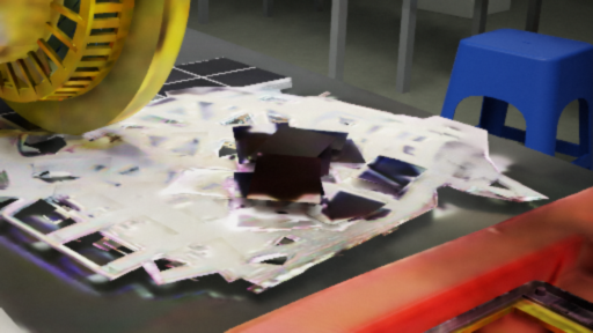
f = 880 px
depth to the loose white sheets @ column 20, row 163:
516 mm.
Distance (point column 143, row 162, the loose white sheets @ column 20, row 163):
71 mm.
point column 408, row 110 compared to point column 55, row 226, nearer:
Point column 55, row 226.
